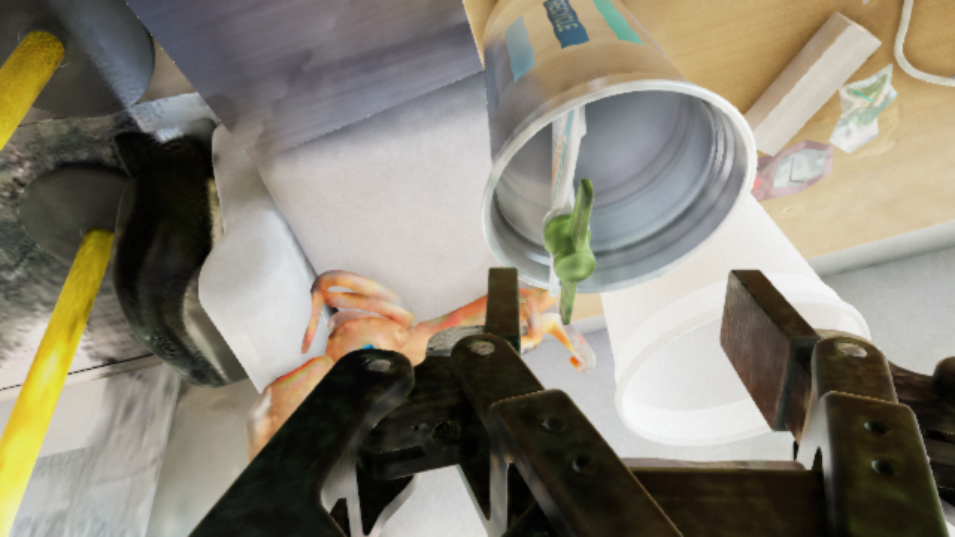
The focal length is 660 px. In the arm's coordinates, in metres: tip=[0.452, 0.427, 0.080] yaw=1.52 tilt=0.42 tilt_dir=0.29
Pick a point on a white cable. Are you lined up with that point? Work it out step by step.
White cable: pixel (906, 17)
Where the gripper would land: (519, 16)
Offset right in the picture ≈ 0.202 m
Offset up in the picture ≈ -0.028 m
Picture right, in the arm's axes = (cos(yaw), sin(yaw)) = (cos(1.52), sin(1.52)) = (0.051, 0.999)
Picture up, in the arm's axes = (-sin(yaw), cos(yaw)) = (-0.999, 0.051)
Move = offset right * picture right + offset up * picture up = 0.202 * (0.051, 0.999) + (-0.028) * (-0.999, 0.051) = (0.038, 0.200) m
New position = tip + move = (0.452, 0.427) + (0.038, 0.200) = (0.490, 0.627) m
Distance to move = sqrt(0.038^2 + 0.200^2) = 0.204 m
Lined up (within 0.02 m)? 0.204 >= 0.02, so no
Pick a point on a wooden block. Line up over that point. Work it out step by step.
Wooden block: pixel (811, 79)
Where the gripper would land: (519, 16)
Offset right in the picture ≈ 0.155 m
Offset up in the picture ≈ -0.053 m
Picture right, in the arm's axes = (cos(yaw), sin(yaw)) = (cos(1.52), sin(1.52)) = (0.051, 0.999)
Picture up, in the arm's axes = (-sin(yaw), cos(yaw)) = (-0.999, 0.051)
Move = offset right * picture right + offset up * picture up = 0.155 * (0.051, 0.999) + (-0.053) * (-0.999, 0.051) = (0.061, 0.152) m
New position = tip + move = (0.452, 0.427) + (0.061, 0.152) = (0.513, 0.579) m
Distance to move = sqrt(0.061^2 + 0.152^2) = 0.164 m
Already lined up (within 0.02 m)? 0.164 >= 0.02, so no
